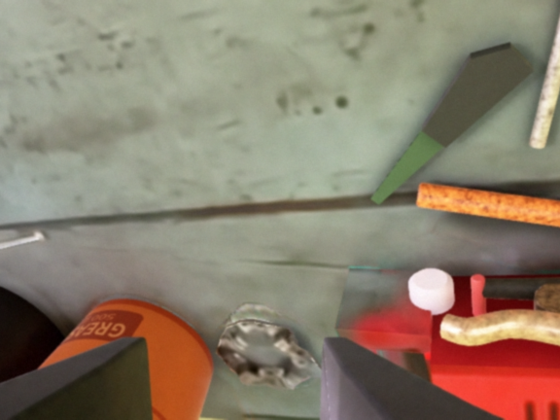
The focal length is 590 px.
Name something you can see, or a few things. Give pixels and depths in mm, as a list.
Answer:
- green blade scraper [477,94]: 239 mm
- crumpled silvery-brown ring [253,362]: 373 mm
- short thin off-white rod [544,108]: 237 mm

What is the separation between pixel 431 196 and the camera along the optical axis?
26.5cm

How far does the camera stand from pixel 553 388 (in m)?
0.247

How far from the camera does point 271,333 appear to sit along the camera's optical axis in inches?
13.87

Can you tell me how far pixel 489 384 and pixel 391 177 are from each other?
10.0 cm

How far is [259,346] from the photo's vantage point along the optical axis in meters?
0.361

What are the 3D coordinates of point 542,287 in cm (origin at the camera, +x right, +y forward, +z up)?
(11.3, 25.4, -3.3)

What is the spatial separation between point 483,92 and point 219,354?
231 mm

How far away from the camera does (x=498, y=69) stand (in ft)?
0.760

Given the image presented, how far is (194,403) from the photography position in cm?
35.3

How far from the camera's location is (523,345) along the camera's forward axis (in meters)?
0.254

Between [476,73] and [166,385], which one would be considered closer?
[476,73]

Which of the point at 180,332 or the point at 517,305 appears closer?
the point at 517,305

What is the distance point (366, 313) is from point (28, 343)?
0.781 feet

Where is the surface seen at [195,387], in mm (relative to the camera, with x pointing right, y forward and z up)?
(-51, 357, -108)

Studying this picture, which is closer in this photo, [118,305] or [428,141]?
[428,141]

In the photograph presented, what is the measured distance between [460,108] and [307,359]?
0.186 metres

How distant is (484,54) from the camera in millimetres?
230
